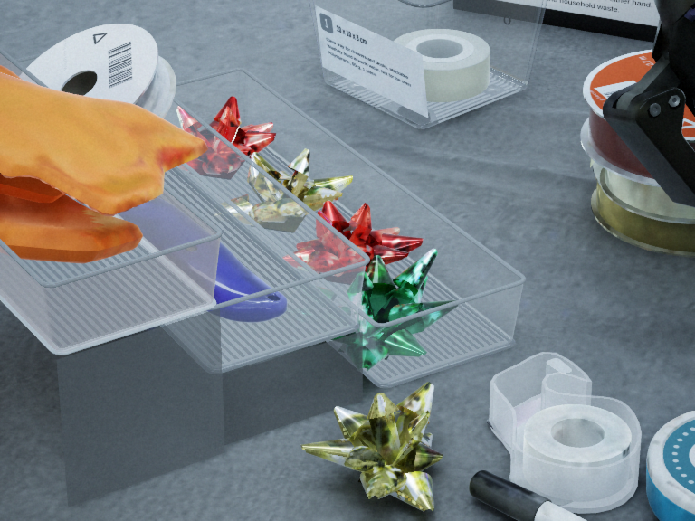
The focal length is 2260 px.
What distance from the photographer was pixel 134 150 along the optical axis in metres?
0.897

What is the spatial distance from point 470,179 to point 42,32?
0.980 ft

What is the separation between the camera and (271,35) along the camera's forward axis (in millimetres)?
1278

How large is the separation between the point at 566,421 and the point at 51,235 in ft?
0.712

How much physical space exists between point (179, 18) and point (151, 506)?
477 millimetres

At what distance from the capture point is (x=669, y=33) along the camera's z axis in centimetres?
91.0

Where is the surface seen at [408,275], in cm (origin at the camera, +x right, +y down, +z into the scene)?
(2.7, 0.7, 99.0)

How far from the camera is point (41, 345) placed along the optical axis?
0.990 m

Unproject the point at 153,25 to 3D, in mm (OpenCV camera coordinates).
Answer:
(-111, -134, 1291)

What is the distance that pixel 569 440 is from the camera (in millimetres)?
906

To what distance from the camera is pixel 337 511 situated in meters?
0.882

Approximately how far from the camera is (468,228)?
108.0 cm

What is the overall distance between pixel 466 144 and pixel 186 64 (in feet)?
0.589

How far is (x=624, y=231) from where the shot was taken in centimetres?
106.9

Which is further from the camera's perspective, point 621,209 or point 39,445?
point 621,209

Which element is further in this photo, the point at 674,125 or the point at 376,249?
the point at 376,249

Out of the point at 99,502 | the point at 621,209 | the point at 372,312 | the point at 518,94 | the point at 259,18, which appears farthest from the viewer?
the point at 259,18

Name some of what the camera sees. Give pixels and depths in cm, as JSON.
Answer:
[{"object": "small clear tape roll", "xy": [545, 448], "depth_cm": 88.3}, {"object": "gold bow", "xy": [395, 435], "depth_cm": 90.5}]
